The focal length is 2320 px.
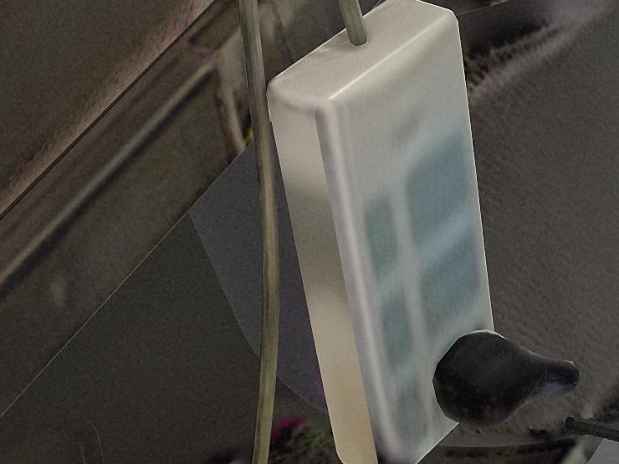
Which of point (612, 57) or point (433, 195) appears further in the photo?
point (612, 57)

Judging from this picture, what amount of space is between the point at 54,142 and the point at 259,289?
0.490 m

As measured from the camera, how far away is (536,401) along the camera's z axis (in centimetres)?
120.6

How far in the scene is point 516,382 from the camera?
2.891ft

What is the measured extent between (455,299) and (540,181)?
0.247 metres

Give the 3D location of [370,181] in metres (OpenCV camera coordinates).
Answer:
(0.021, -0.018, 0.816)

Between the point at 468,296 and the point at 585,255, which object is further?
the point at 585,255

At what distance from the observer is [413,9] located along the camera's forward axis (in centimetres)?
82.8

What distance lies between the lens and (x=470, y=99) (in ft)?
3.568

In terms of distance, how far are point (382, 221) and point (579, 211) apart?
1.049 ft

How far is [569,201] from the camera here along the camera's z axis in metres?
1.127

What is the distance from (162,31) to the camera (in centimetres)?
79.7

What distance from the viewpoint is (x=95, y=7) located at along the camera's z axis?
76.2 centimetres

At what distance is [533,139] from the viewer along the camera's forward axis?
3.618 feet

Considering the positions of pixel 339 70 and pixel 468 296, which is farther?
pixel 468 296

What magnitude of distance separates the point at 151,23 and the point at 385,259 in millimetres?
125

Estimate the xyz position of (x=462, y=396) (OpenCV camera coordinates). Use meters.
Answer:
(0.058, 0.063, 0.882)
